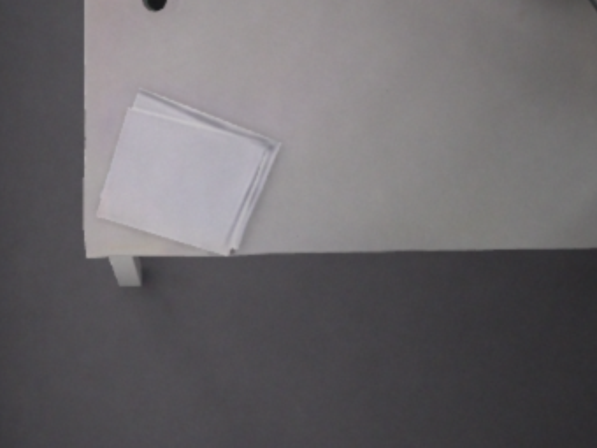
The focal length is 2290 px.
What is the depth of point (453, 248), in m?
4.397
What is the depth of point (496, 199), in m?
4.412
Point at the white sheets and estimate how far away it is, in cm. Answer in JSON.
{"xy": [208, 180], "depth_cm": 442.7}
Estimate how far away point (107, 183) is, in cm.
443.0
